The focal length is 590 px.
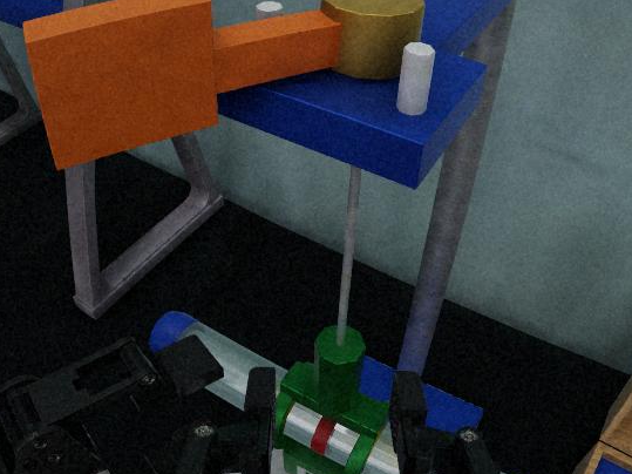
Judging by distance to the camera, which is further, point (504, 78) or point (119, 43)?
point (504, 78)

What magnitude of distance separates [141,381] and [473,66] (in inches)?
5.44

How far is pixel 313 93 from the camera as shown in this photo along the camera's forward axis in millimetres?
105

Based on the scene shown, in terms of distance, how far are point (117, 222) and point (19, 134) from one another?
0.213m

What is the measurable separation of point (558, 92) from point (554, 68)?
0.051ft

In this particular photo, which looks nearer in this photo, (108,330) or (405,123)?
(405,123)

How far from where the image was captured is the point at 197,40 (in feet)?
0.296

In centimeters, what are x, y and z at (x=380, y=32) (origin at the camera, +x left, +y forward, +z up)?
(-1.1, 10.1, 3.7)

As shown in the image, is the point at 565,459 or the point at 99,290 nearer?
the point at 565,459

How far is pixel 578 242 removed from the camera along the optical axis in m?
0.382

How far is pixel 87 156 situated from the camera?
0.094 m

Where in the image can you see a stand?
(120, 95)

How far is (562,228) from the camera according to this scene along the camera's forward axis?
0.382 metres

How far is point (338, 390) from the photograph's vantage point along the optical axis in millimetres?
190

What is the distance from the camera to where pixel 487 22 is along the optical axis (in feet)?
0.504

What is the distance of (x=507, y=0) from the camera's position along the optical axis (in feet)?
0.547

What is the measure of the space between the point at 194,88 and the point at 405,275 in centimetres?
41.6

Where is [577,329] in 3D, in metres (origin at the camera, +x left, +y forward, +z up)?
(-0.205, 0.430, -0.076)
